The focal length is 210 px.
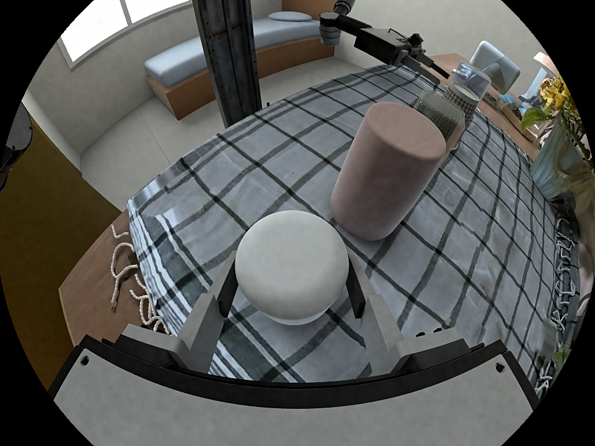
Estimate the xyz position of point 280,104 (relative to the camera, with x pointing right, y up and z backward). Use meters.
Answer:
(-0.026, 0.183, -0.285)

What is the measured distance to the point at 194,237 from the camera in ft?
0.619

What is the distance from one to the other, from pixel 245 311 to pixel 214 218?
0.097m

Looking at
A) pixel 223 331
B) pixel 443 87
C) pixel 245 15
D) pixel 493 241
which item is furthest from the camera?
pixel 443 87

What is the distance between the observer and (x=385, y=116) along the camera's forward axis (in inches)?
4.47

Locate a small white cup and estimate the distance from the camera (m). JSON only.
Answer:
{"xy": [289, 245], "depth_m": 0.103}

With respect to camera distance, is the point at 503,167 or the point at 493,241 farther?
the point at 503,167

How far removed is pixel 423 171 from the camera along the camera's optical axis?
107 mm

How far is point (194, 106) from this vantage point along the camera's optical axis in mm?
1432

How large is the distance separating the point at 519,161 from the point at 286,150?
54.8 centimetres

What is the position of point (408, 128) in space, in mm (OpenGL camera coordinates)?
(71, 60, -110)

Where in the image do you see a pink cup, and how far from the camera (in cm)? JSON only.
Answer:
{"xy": [393, 148], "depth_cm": 10.2}

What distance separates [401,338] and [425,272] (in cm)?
14.7

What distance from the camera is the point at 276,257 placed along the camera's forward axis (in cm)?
10.0

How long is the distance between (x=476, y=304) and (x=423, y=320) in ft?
0.263

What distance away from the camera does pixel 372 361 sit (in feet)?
0.233

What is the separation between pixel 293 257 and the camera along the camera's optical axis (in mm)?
100

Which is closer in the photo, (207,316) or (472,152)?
(207,316)

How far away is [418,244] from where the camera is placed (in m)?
0.192
